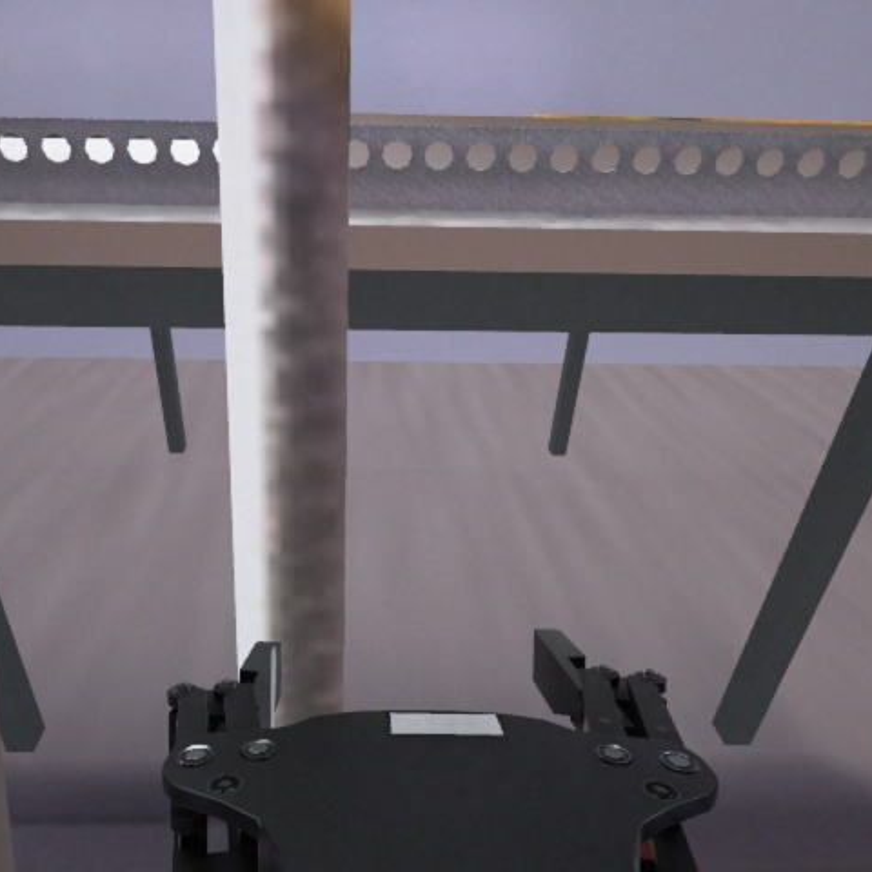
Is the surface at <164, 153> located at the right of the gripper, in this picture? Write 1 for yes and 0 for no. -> 0
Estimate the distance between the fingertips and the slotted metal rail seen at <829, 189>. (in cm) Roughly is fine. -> 30cm
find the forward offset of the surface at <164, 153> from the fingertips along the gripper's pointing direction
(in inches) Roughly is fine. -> 4in
